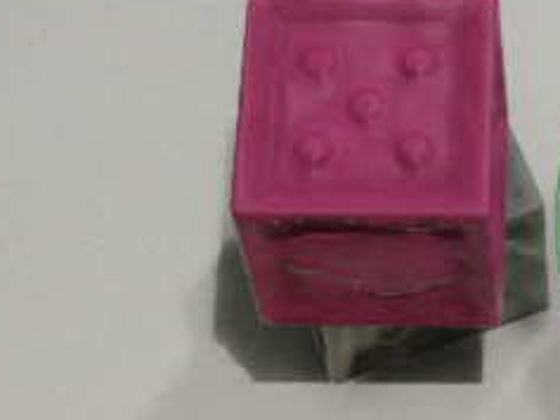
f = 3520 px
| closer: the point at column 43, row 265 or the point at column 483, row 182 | point at column 483, row 182 |
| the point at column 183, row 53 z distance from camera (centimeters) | 86.5 |
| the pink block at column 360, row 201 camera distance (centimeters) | 72.2 |
